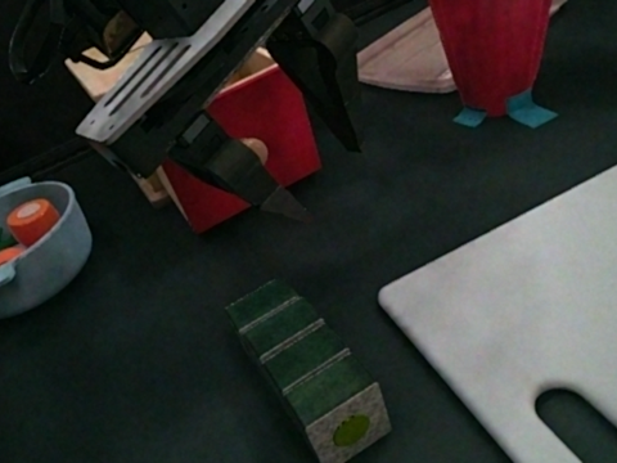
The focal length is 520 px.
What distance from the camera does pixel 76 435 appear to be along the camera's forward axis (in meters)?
0.285

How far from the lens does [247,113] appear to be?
0.362 meters

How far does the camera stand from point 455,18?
37.6 cm

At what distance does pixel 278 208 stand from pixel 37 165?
40.6 centimetres

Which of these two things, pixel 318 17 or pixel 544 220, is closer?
pixel 318 17

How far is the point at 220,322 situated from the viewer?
32.5 centimetres

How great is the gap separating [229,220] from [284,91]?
10.8 cm

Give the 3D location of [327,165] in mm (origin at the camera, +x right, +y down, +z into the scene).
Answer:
(15, -55, 435)

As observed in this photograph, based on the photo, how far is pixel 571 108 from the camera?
0.407m

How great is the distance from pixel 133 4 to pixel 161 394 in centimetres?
20.4

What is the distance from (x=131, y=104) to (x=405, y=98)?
0.328 m

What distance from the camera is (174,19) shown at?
221 millimetres

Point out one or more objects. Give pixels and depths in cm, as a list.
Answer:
- green sushi slice (297,324): 25.5 cm
- red container (505,30): 36.9 cm

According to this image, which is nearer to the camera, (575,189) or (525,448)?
(525,448)

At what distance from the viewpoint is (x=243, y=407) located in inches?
10.72

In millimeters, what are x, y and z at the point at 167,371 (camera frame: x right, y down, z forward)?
(-83, 82, 304)

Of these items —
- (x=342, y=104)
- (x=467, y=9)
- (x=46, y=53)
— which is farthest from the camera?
(x=467, y=9)

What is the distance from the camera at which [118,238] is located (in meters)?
0.430
